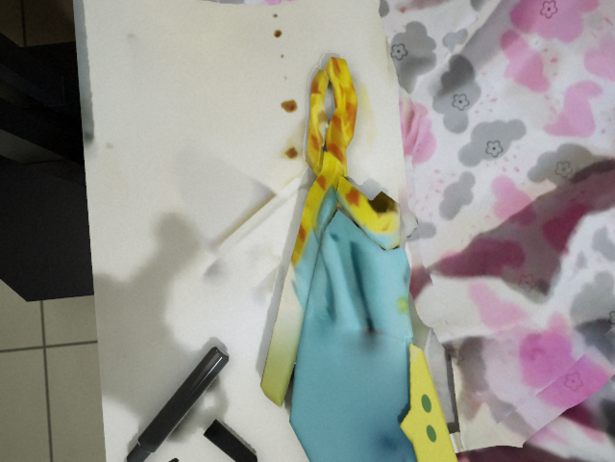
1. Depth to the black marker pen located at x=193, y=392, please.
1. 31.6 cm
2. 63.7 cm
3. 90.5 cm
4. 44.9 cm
4
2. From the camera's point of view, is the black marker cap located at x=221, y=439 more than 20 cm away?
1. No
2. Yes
2
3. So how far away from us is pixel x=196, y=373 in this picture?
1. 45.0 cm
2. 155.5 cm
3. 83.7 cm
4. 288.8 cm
1
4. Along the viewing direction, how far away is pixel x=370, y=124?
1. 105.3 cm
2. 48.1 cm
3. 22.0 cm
2
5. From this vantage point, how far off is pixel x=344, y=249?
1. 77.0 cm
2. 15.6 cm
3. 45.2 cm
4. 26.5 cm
3
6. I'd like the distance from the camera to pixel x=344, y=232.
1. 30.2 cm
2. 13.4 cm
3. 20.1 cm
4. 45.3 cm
4
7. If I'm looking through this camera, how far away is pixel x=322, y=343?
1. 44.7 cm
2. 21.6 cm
1
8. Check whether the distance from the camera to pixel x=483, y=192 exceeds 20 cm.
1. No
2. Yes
2
